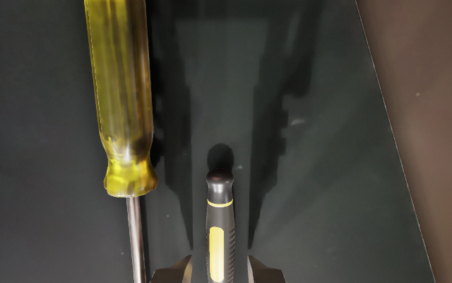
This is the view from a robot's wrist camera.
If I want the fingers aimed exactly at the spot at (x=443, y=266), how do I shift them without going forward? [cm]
right: 12.3 cm, down: 0.9 cm
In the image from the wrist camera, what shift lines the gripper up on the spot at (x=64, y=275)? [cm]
left: 8.4 cm, down: 1.1 cm
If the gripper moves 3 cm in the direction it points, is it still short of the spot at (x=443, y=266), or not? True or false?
false
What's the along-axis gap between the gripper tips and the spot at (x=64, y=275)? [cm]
~0.7 cm
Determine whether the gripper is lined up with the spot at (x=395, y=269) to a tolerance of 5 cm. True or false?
false
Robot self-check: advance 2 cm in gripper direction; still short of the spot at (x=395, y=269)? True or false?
false
